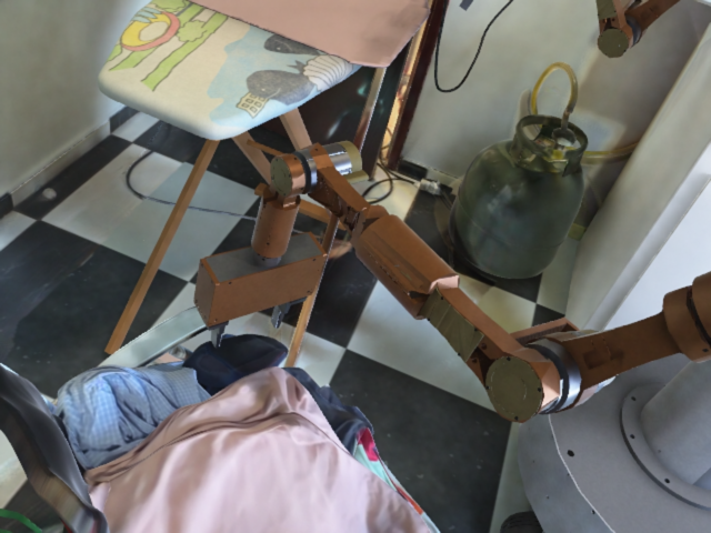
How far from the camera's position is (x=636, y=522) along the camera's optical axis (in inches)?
41.24

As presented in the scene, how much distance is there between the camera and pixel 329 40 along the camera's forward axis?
3.435ft

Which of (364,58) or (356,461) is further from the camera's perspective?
(364,58)

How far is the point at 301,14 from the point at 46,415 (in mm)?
746

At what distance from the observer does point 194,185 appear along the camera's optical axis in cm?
143.0

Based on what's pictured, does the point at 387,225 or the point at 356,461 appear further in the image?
the point at 356,461

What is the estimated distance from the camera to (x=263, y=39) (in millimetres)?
1012

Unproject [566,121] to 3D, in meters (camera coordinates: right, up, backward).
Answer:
(0.535, 0.368, -1.705)

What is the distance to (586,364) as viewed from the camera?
1.917 feet

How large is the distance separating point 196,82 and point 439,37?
2.526ft

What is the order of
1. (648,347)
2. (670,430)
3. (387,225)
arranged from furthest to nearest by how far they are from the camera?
(670,430) → (387,225) → (648,347)

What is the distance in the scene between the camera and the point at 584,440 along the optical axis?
3.741ft

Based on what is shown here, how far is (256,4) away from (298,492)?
29.76 inches

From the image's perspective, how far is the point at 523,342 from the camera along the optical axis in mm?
636

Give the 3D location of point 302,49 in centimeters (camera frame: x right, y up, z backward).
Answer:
(-8.0, 32.9, -101.6)

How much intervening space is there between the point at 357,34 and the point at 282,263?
45.9 centimetres

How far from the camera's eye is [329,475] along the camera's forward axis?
79.1 centimetres
